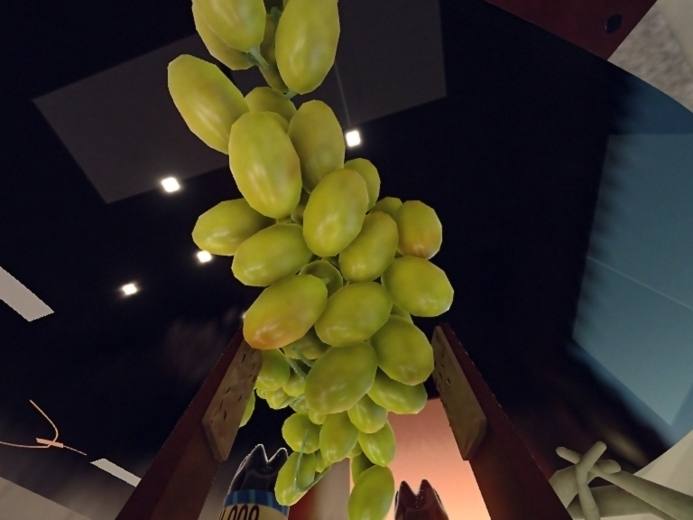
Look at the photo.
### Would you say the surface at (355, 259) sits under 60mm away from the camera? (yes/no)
no

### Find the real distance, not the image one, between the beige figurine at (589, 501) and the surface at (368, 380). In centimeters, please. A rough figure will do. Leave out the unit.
36

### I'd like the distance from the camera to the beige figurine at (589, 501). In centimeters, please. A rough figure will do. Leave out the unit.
25

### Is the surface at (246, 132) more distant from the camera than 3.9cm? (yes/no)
yes

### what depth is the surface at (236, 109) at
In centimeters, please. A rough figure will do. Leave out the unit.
8

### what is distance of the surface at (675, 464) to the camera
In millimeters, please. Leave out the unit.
997

